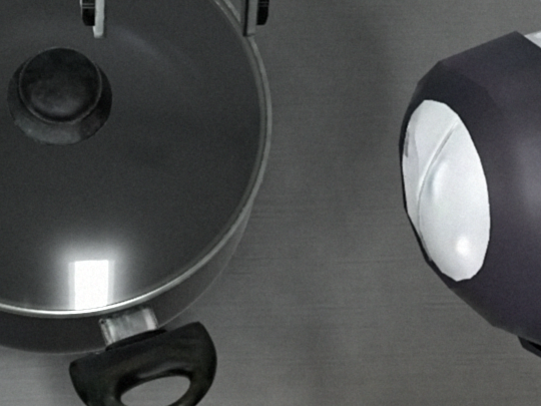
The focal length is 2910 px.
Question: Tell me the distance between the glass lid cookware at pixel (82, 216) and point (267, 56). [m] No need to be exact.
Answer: 0.2 meters.

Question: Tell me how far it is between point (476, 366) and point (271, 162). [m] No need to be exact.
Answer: 0.2 meters.

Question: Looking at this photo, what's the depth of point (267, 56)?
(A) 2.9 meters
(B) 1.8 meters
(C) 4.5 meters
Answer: (B) 1.8 meters

